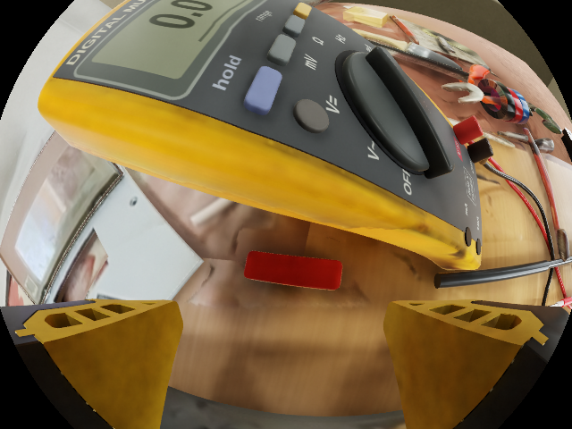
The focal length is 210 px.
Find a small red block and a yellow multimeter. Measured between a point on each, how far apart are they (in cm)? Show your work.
Small red block: at (293, 267), depth ≈ 10.7 cm
Yellow multimeter: at (357, 141), depth ≈ 4.4 cm
Difference in the image plane ≈ 4.7 cm
Depth difference = 10.7 - 4.4 = 6.3 cm
Distance = √(difference in the image plane² + depth difference²) = √(4.7² + 6.3²) = 7.9 cm
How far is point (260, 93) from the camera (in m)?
0.034
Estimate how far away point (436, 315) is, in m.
0.044
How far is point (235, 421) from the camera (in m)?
0.073
